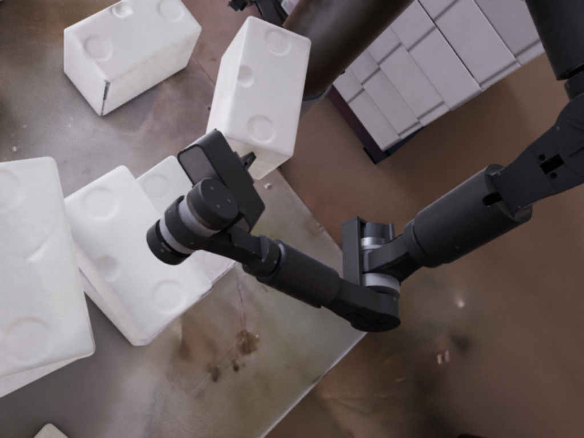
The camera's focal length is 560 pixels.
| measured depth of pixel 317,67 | 110 cm. |
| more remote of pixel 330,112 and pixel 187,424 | Pixel 330,112. |
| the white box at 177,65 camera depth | 115 cm. |
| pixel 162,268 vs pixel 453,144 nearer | Pixel 162,268. |
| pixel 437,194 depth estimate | 236 cm. |
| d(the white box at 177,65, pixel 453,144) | 161 cm. |
